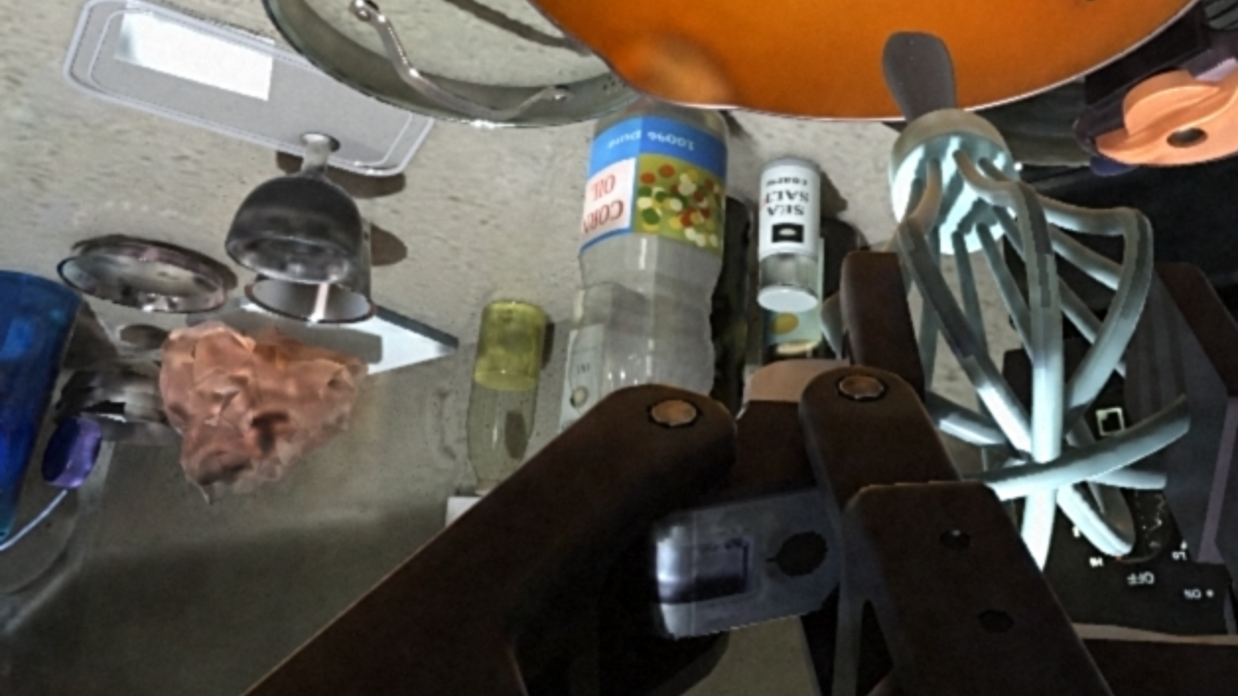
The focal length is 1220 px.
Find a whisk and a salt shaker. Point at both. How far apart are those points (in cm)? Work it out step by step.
Whisk: pixel (933, 172), depth ≈ 21.7 cm
Salt shaker: pixel (783, 261), depth ≈ 83.6 cm
Offset across the image ≈ 5.3 cm
Depth offset = 83.6 - 21.7 = 61.9 cm
Straight-line distance = sqrt(offset across the image^2 + depth offset^2) = sqrt(5.3^2 + 61.9^2) = 62.1 cm
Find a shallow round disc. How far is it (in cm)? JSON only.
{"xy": [156, 290], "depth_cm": 114.5}
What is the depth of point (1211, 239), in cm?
70.8
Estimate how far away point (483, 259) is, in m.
1.067
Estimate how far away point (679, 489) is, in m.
0.108
